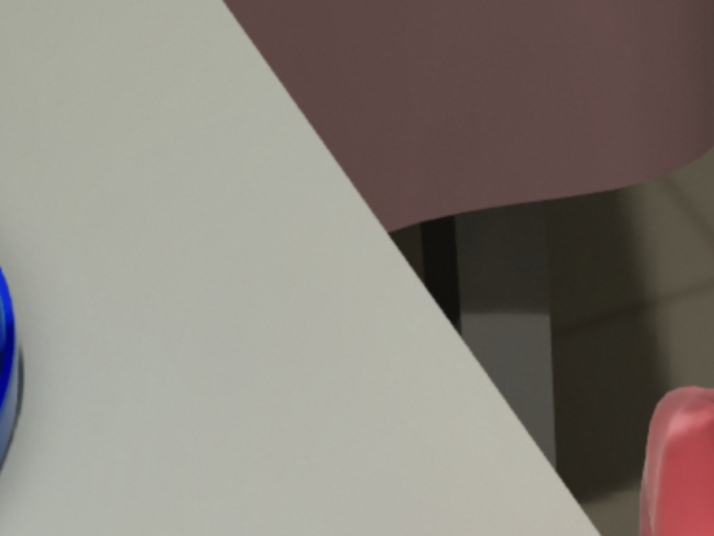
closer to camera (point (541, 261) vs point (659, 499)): point (659, 499)
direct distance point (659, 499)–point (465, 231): 85 cm
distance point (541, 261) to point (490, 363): 5 cm
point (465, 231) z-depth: 123 cm
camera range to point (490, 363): 128 cm
